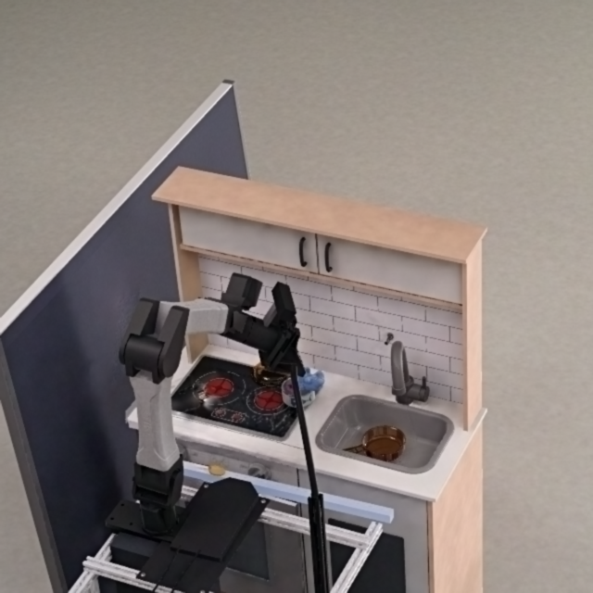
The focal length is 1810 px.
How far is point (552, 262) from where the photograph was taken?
16.844 feet

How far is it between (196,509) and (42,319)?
513mm

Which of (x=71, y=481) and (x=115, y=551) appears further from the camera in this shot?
(x=71, y=481)

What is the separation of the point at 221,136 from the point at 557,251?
4.566 feet

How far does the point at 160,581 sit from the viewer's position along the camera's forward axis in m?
3.214

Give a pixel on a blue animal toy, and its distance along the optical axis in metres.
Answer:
[305,381], 3.535 metres

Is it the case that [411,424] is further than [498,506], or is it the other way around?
[498,506]

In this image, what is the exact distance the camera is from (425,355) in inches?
140.44

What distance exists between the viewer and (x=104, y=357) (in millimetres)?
3814

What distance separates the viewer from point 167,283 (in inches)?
158.24

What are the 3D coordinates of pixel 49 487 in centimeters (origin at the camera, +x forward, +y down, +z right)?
(369.0, 38.9, -50.2)

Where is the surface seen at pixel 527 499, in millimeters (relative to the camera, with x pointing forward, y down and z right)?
(4353, 488, 555)

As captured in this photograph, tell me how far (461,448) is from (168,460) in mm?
597

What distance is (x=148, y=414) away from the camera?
10.499 feet

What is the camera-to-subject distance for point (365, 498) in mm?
3473

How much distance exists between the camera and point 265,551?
368.1 centimetres

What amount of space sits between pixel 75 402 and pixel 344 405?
1.843ft

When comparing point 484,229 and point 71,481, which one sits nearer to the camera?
point 484,229
